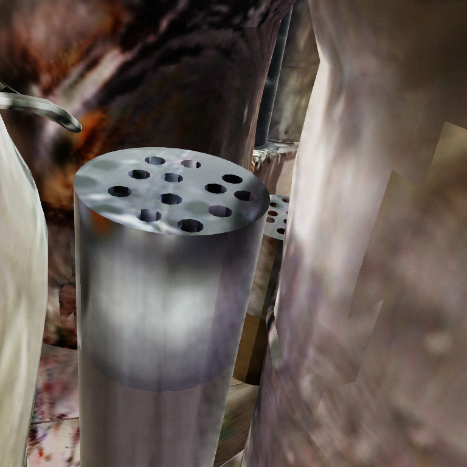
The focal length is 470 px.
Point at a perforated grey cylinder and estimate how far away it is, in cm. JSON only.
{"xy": [172, 211], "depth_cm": 22.6}
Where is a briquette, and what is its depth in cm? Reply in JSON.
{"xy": [109, 430], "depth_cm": 28.5}
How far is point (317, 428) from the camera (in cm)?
26.1
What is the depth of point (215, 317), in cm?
24.4
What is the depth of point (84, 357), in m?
0.28
